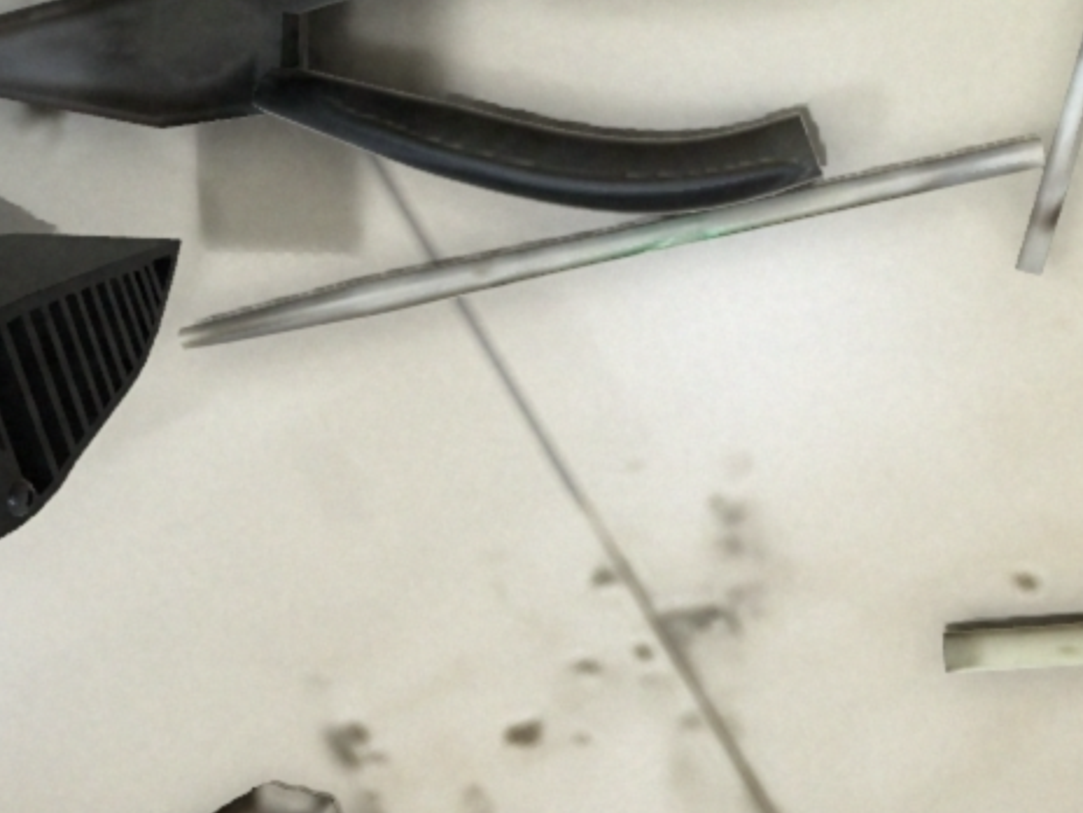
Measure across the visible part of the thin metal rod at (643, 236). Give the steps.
Physical size: about 14.8 cm
Opposite edges: (179, 341), (1043, 147)
Size in the image = sqrt((1043 - 179)^2 + (341 - 147)^2) = 886 px
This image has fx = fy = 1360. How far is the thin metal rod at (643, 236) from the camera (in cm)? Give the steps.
Distance = focal length * physical size / size in the image = 1360 * 14.8 / 886 = 22.7 cm
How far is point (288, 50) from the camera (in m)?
0.221
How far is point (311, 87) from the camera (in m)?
0.219
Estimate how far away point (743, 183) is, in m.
0.211
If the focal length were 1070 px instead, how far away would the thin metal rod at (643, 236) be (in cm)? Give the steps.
Distance = focal length * physical size / size in the image = 1070 * 14.8 / 886 = 17.9 cm
